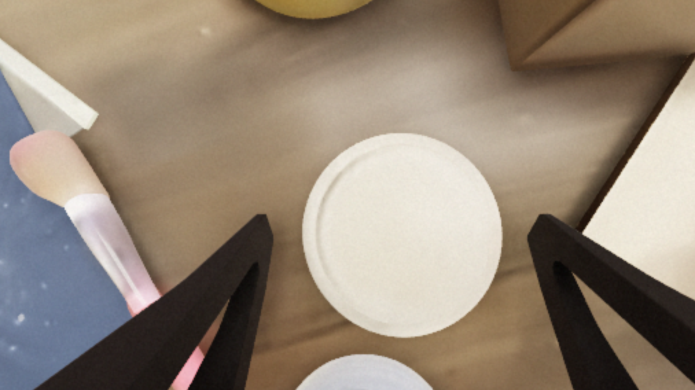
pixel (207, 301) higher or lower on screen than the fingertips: lower
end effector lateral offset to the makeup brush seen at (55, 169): left 13.0 cm
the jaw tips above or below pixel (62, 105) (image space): below
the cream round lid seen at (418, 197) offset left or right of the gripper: right 0.8 cm
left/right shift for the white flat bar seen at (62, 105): left 14.5 cm
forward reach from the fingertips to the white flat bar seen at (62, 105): 4.8 cm
